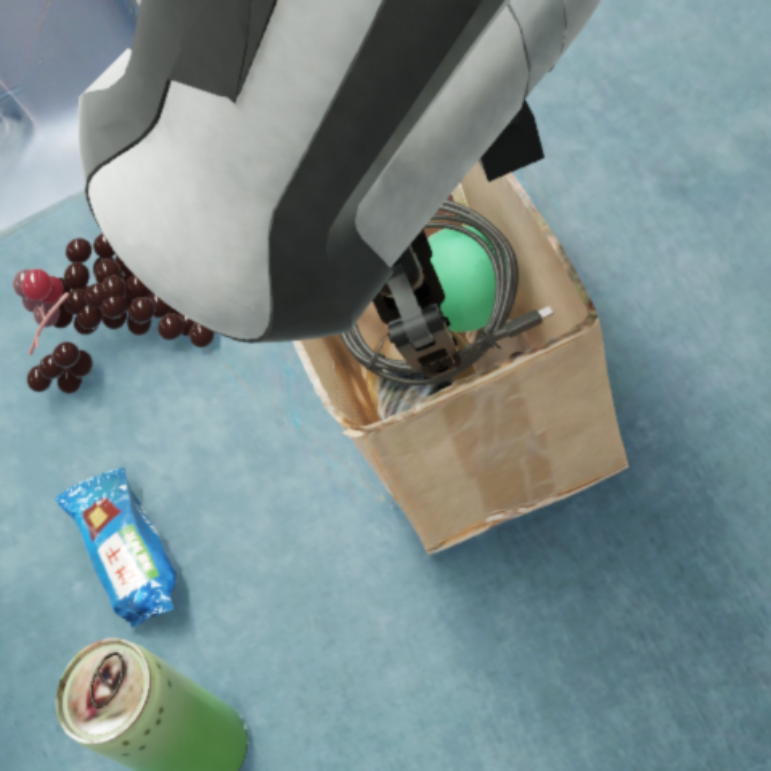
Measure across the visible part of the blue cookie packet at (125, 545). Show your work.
Real span ≈ 4.7 cm
Opposite edges: (91, 563), (156, 530)
Span in the image = √((156 - 91)² + (563 - 530)²) = 73 px
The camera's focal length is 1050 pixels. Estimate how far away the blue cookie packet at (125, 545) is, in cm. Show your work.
Distance from the camera = focal length · real span / span in the image = 1050 · 4.7 / 73 = 67.6 cm
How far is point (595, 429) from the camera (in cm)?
56.9
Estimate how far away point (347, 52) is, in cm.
18.5
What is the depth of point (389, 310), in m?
0.523
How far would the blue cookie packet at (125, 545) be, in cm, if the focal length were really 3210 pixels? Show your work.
Distance from the camera = focal length · real span / span in the image = 3210 · 4.7 / 73 = 206.7 cm
